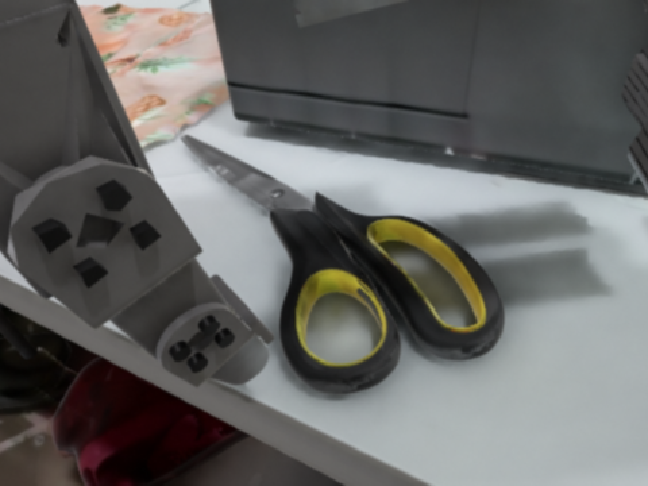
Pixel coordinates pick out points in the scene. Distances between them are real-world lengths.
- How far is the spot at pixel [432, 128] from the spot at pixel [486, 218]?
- 55 millimetres
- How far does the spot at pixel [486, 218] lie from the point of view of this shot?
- 218 millimetres
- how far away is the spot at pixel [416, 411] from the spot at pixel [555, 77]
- 150 millimetres
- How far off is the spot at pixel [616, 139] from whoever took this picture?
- 204 millimetres
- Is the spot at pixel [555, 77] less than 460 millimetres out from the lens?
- yep
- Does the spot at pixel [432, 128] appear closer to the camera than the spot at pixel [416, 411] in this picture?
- nope
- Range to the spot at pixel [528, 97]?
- 211 millimetres
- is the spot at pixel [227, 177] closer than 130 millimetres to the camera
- nope
